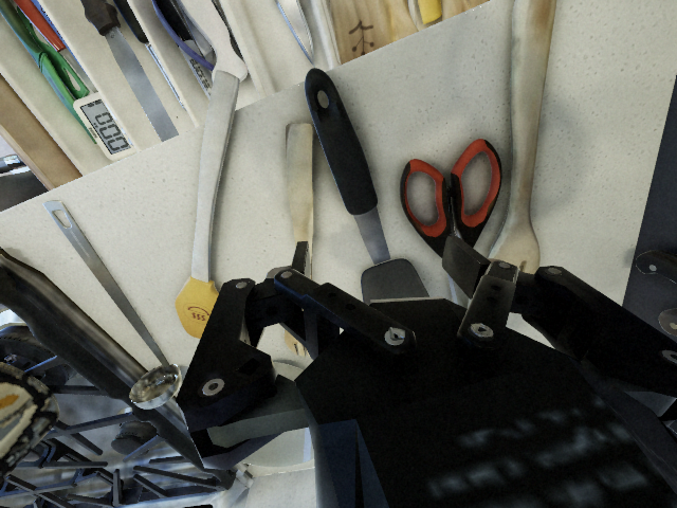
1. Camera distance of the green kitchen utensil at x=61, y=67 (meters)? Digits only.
0.332
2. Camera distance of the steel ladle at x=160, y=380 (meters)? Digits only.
0.383
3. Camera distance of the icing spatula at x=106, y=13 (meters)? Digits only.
0.284
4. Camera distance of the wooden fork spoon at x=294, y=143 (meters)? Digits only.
0.226
